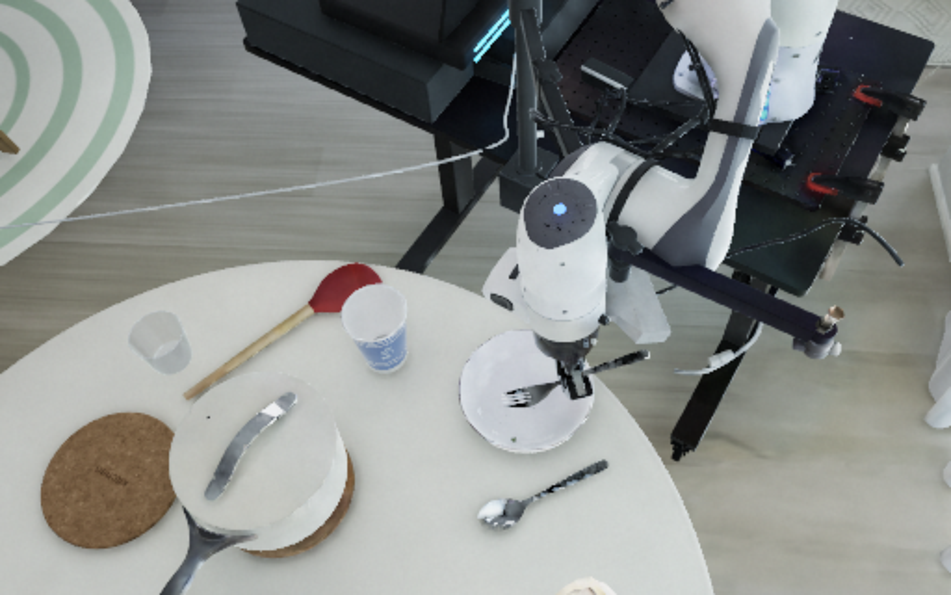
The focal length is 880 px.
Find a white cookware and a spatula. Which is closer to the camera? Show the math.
White cookware: at (281, 456), depth: about 104.2 cm
Spatula: at (351, 281), depth: about 131.5 cm
Comparison: 104.2 < 131.5
Answer: white cookware
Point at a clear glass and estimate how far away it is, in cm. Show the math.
Pixel: (168, 331)
Edges: (139, 319), (186, 366)
Span in pixels = sqrt((186 - 139)^2 + (366 - 319)^2) = 66 px
Real span: about 9.2 cm
Distance = focal length * real span / span in pixels = 880 * 9.2 / 66 = 122.7 cm
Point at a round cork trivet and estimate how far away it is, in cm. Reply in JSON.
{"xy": [125, 454], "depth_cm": 118.7}
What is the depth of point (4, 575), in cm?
111.9
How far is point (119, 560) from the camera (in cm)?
111.9
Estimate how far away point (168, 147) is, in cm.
254.5
